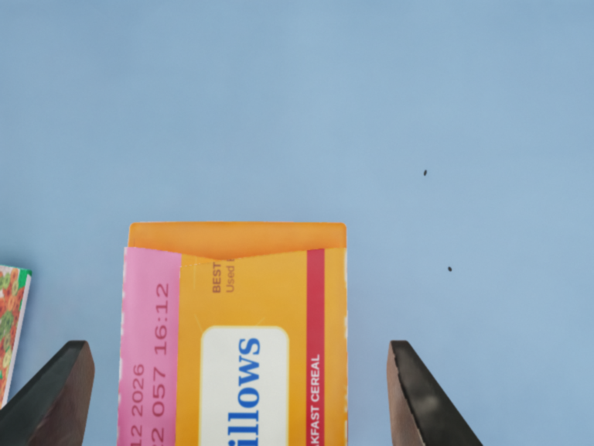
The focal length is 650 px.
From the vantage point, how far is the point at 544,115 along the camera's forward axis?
0.828 ft

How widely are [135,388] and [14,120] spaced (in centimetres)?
16.8

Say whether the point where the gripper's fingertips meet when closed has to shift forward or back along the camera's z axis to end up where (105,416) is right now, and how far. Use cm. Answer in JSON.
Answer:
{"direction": "forward", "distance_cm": 10.2}

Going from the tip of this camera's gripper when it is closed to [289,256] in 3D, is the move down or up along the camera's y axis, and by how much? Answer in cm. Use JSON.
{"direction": "up", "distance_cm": 2.2}

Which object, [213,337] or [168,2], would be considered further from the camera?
[168,2]

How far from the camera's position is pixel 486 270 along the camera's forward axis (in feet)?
0.80

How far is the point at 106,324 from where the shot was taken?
0.799 feet

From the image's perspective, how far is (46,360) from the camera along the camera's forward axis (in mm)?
242

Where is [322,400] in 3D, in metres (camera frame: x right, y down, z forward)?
(0.005, 0.034, 0.123)

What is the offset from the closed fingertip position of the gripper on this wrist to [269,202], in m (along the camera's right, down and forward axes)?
(0.001, -0.036, 0.112)

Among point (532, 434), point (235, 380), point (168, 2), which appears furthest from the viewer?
point (168, 2)

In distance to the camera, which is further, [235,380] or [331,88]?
[331,88]

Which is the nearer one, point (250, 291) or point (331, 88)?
point (250, 291)

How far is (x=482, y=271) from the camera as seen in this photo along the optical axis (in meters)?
0.24

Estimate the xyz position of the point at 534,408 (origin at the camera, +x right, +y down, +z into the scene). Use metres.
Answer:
(0.087, 0.068, 0.238)

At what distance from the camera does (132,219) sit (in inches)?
9.78

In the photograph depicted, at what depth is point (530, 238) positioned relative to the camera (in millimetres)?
246

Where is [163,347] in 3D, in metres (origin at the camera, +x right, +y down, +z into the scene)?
(-0.026, 0.024, 0.125)

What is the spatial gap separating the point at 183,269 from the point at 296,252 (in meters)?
0.02

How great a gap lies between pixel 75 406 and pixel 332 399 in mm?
50

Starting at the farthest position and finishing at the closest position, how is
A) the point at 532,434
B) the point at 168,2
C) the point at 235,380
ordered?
1. the point at 168,2
2. the point at 532,434
3. the point at 235,380

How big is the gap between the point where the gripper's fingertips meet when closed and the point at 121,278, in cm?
12.2

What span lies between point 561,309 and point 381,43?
12.3cm

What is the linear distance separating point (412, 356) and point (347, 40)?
163 mm

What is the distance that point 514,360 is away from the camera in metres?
0.24

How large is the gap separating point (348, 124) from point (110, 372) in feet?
0.43

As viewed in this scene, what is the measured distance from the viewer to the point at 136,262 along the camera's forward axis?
12.7 centimetres
